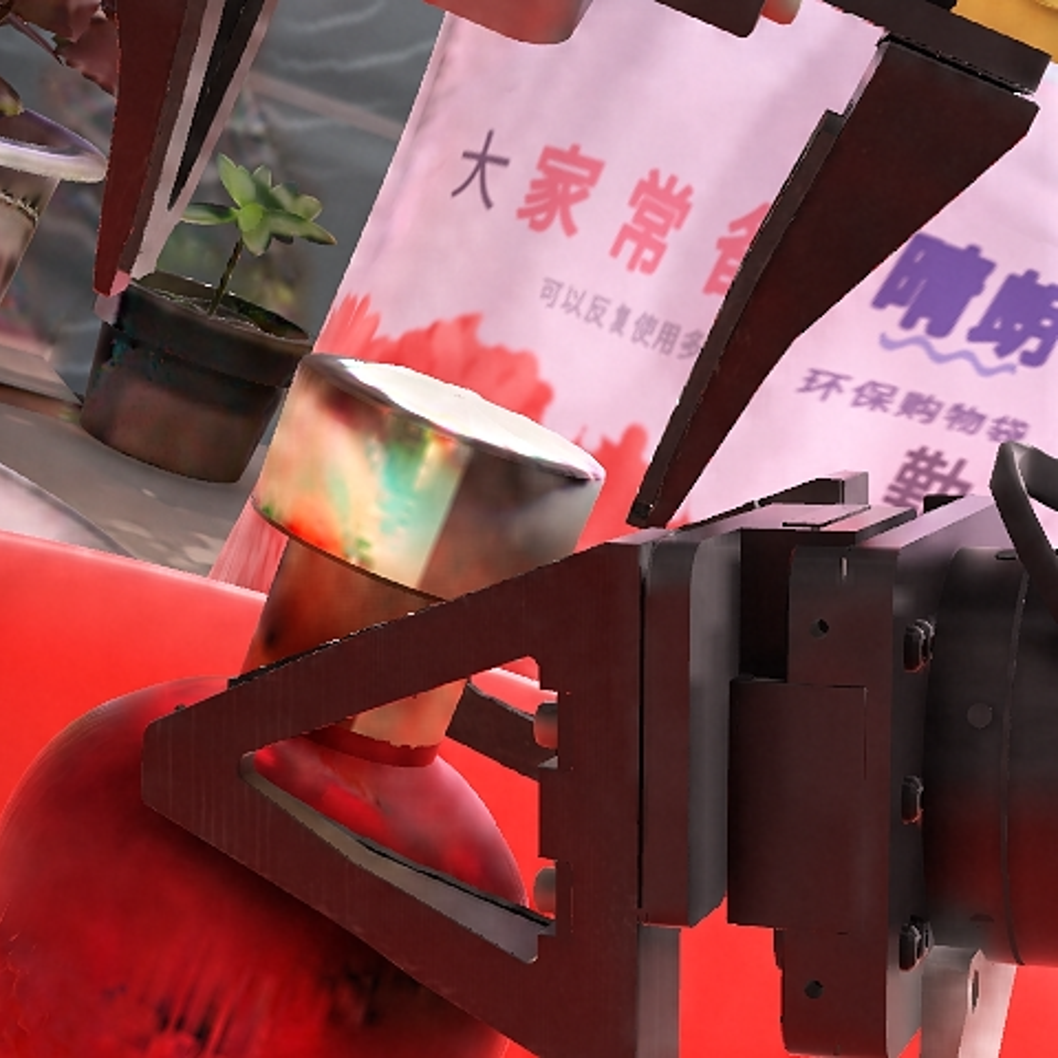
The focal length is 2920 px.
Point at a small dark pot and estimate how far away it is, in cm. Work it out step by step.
Position in the image: (155, 395)
Edge pixels: (128, 455), (282, 183)
Size in pixels = sqrt((282 - 128)**2 + (455 - 183)**2) = 313 px
True size ~ 16.2 cm
Distance = focal length * true size / size in pixels = 2920 * 16.2 / 313 = 151.1 cm
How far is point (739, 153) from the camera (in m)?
0.670
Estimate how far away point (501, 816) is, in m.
0.597
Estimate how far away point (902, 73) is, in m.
0.368
